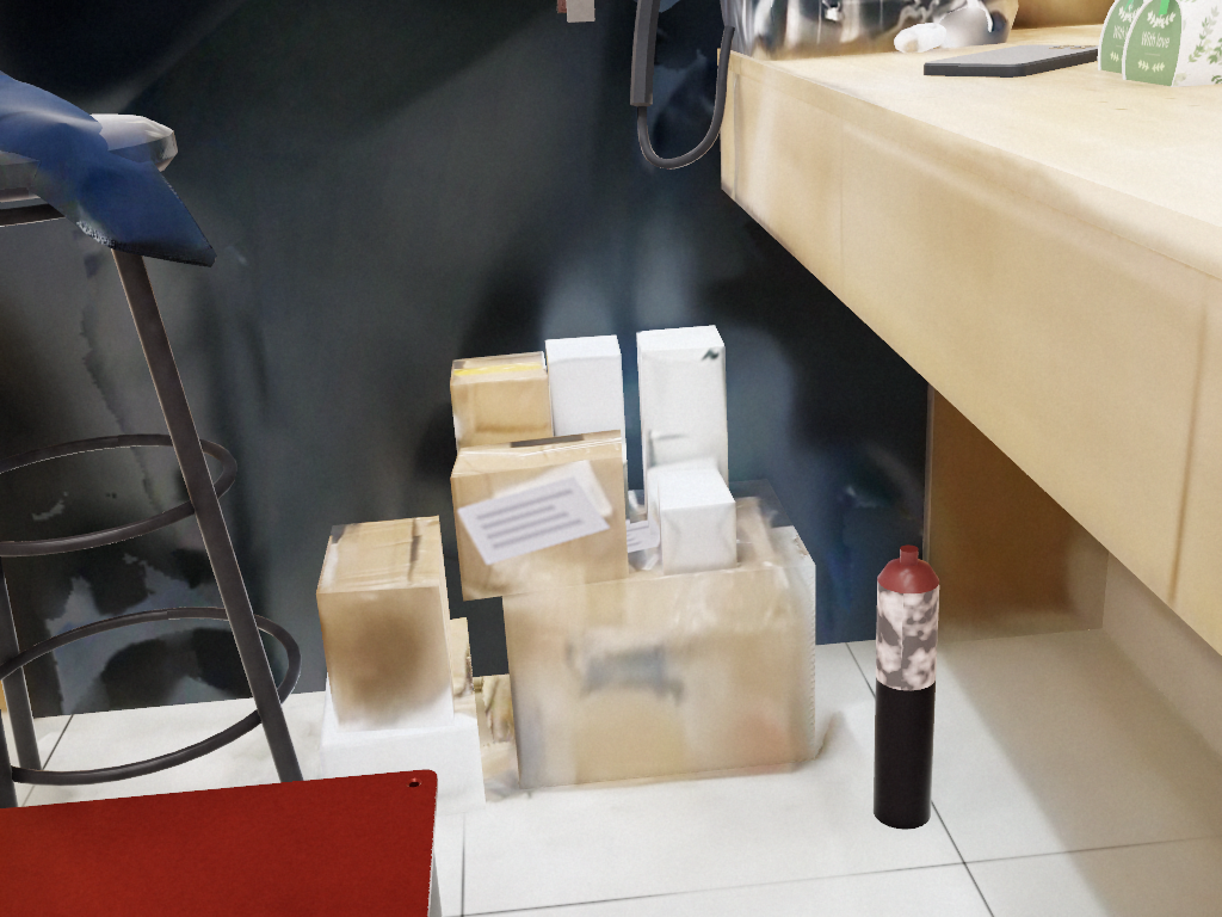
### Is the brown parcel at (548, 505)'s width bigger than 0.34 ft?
Yes

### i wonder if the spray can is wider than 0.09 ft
Yes

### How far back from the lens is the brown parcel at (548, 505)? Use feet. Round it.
About 5 ft from the camera.

